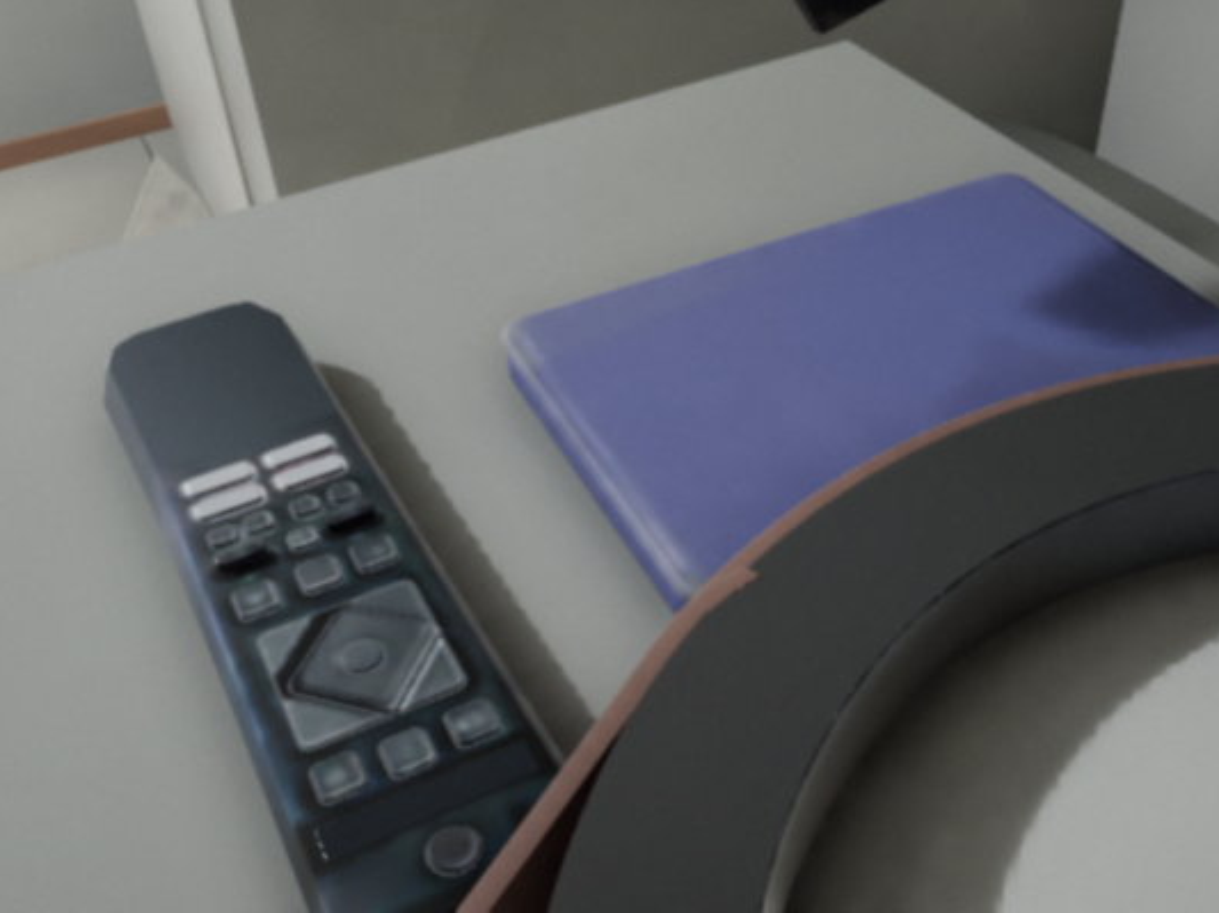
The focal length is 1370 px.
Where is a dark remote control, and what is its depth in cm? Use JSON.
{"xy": [245, 506], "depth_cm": 29.2}
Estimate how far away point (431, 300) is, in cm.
38.4
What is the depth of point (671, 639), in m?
0.230
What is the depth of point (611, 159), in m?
0.441
